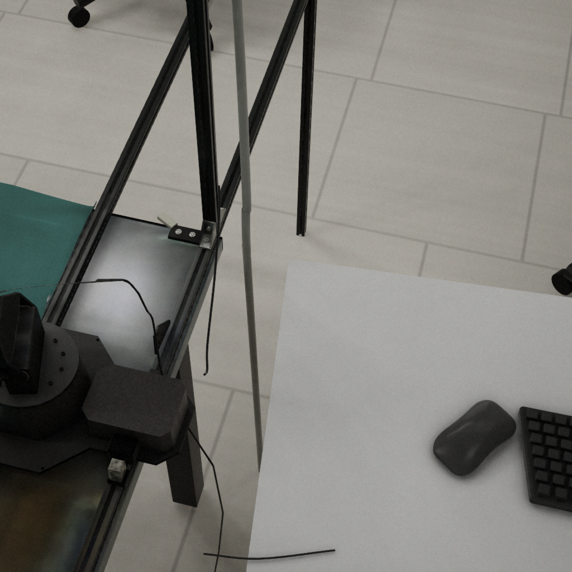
Query: Which is farther away in this picture, the mouse near column 459, row 451 or the spot at pixel column 371, row 232?
[A] the spot at pixel column 371, row 232 [B] the mouse near column 459, row 451
Result: A
Query: I need to know: is the spot at pixel column 149, row 559 nearer the camera than the spot at pixel column 29, row 487 is?
[A] No [B] Yes
Result: A
Query: Say the depth of the spot at pixel column 384, row 416.
[A] 46 cm [B] 138 cm [C] 67 cm [D] 96 cm
Result: B
Query: If you stretched a string from the mouse near column 459, row 451 straight to the spot at pixel column 149, row 559, how long would it be?
[A] 89 cm [B] 157 cm
Result: A
